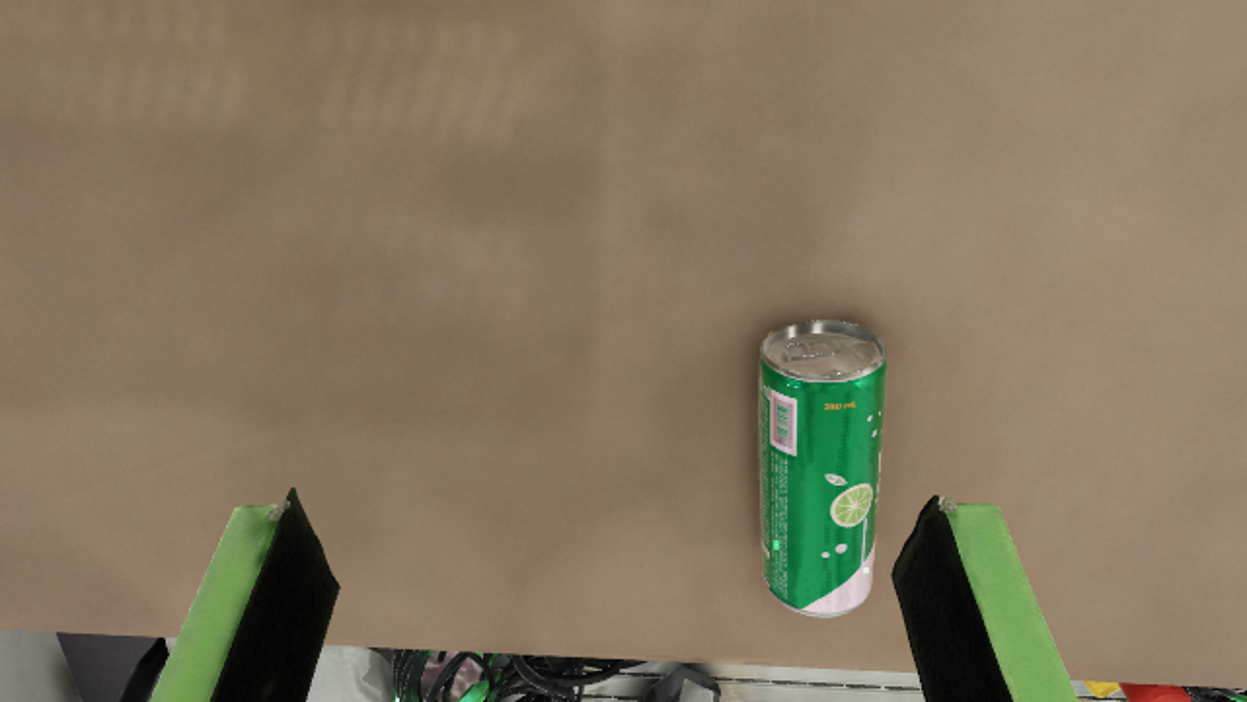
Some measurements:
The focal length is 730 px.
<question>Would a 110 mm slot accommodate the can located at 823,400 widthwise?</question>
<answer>yes</answer>
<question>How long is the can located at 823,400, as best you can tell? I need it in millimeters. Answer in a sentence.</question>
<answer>The maximum extent of the can located at 823,400 is roughly 138 mm.</answer>
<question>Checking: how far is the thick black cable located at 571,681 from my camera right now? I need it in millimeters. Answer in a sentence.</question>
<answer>The distance between the camera and the thick black cable located at 571,681 comes out to 561 mm.</answer>
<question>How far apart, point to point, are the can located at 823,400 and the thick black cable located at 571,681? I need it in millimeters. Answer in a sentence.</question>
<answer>In the real scene, the can located at 823,400 and the thick black cable located at 571,681 are separated by 379 mm, point to point.</answer>
